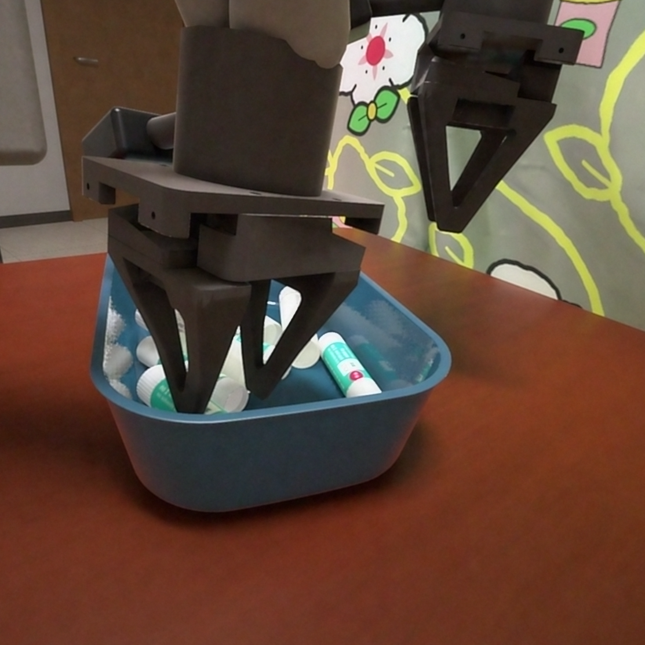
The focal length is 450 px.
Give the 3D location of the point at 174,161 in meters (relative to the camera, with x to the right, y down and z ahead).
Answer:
(-0.052, -0.057, 0.160)

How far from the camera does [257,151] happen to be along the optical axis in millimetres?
146

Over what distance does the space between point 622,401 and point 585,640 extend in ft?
0.651

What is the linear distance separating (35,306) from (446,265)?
0.438 metres

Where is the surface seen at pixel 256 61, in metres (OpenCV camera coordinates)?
(-0.020, -0.079, 0.136)

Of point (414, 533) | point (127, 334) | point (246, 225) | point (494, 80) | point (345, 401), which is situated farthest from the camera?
point (127, 334)

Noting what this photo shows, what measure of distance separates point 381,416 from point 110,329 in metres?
0.135

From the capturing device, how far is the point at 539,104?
0.728 ft

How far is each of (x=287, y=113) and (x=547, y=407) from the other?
253 mm

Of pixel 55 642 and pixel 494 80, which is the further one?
pixel 494 80

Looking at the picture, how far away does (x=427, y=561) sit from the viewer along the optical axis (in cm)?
18.6

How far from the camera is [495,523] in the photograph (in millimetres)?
207

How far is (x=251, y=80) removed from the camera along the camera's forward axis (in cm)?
13.8

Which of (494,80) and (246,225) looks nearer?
(246,225)

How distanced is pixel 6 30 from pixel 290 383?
1.448 ft

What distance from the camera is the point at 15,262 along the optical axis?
43.5 cm

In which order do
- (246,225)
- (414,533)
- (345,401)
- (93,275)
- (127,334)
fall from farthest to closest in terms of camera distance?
(93,275) → (127,334) → (414,533) → (345,401) → (246,225)

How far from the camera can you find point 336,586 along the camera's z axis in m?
0.173

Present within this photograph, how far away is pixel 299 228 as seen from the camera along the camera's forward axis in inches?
6.31

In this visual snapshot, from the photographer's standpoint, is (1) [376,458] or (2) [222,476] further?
(1) [376,458]

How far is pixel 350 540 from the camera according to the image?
0.192 meters

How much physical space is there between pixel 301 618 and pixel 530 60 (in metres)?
0.269

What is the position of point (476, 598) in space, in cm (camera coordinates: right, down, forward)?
(5.9, 10.6, 17.4)
